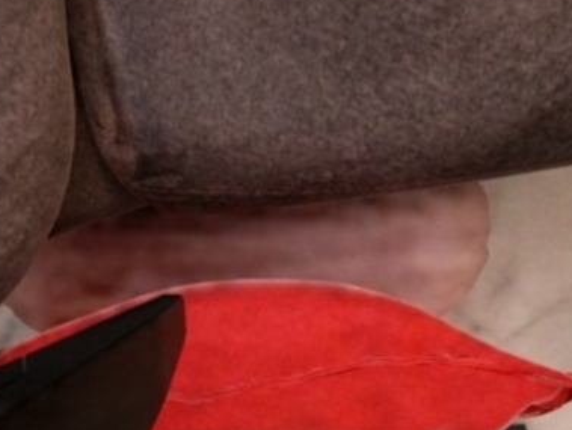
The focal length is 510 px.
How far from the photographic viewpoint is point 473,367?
0.22m

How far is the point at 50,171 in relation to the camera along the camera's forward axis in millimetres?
222

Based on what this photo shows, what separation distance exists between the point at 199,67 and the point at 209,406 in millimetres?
149

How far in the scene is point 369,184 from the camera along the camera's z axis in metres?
0.27

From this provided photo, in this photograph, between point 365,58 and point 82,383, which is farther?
point 365,58

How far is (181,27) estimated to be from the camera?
0.777ft

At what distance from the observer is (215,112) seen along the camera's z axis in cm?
24.8

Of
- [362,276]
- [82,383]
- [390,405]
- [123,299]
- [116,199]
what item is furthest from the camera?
[123,299]

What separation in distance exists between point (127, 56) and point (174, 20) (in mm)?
31

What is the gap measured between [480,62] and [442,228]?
0.593 ft

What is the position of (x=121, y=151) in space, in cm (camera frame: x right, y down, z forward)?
(-8.4, -3.4, 27.3)

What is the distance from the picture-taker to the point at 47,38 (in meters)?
0.21

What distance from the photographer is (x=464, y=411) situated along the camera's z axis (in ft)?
0.72

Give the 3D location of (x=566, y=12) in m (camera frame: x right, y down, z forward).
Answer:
(0.119, -0.085, 0.197)

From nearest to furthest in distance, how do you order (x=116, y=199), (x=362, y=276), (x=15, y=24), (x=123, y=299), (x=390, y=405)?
(x=15, y=24) → (x=390, y=405) → (x=116, y=199) → (x=362, y=276) → (x=123, y=299)

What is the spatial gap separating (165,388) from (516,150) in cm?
21.1

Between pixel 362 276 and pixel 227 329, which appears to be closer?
pixel 227 329

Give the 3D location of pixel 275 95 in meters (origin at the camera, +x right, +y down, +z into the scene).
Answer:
(-0.004, -0.057, 0.237)

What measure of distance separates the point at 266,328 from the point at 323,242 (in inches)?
6.83

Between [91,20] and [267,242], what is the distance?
204 mm

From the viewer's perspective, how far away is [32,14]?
0.21m

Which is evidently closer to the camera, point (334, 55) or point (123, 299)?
point (334, 55)

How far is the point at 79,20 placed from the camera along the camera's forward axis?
257 mm
